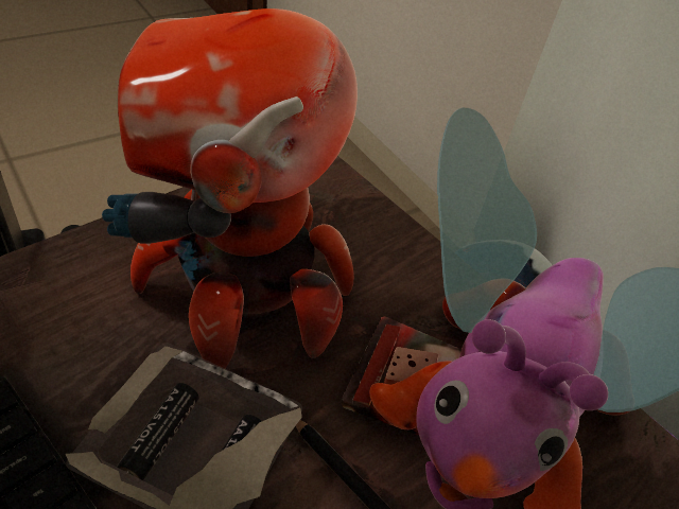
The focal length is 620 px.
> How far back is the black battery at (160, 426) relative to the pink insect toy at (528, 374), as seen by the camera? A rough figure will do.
0.05 metres
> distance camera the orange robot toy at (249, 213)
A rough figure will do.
0.29 metres
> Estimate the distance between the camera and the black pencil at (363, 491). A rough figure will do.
0.29 metres
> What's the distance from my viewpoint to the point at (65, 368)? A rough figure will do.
0.33 metres
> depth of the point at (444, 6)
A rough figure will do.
1.30 metres
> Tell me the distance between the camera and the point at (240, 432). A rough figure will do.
0.30 metres
